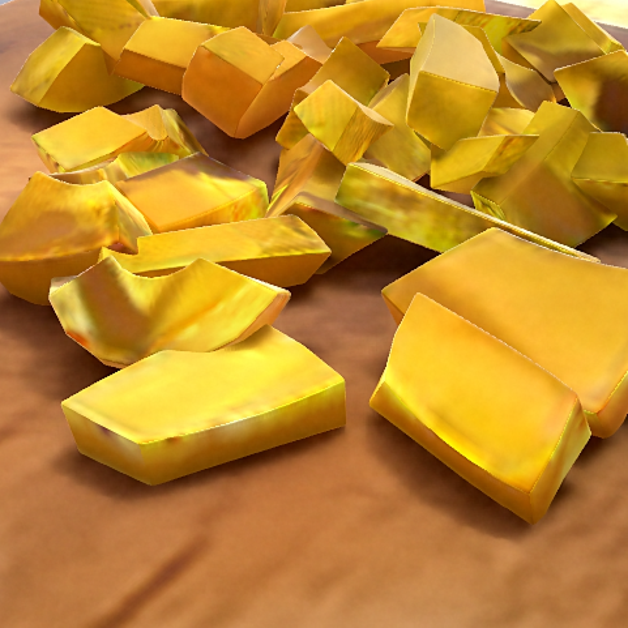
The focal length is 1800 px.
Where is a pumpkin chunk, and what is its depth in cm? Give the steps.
Location: (538, 174)
Edges: (35, 133), (624, 133)
Size in the image = 624 - 35 = 589 px
Real size ~ 13.0 cm
Depth = focal length * real size / size in the image = 1800 * 13.0 / 589 = 39.7 cm
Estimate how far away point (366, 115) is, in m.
0.399
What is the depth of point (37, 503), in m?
0.299
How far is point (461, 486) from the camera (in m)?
0.308
